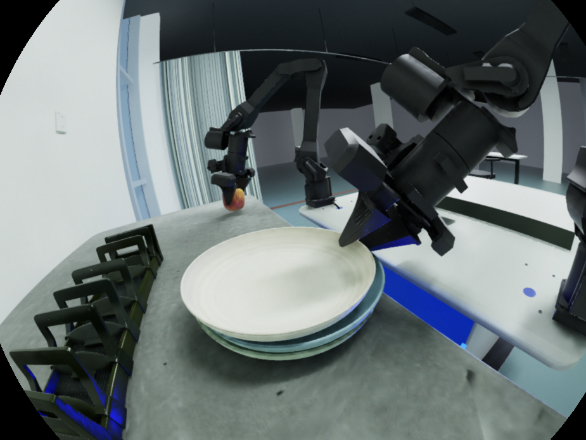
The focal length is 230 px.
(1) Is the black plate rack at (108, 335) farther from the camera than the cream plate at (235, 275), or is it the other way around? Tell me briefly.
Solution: Looks like the cream plate.
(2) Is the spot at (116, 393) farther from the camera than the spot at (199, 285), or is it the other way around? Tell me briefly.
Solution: Looks like the spot at (199, 285).
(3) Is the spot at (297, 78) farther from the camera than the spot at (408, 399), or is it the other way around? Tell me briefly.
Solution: Looks like the spot at (297, 78).
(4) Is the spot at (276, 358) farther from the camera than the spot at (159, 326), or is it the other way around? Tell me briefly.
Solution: Looks like the spot at (159, 326).
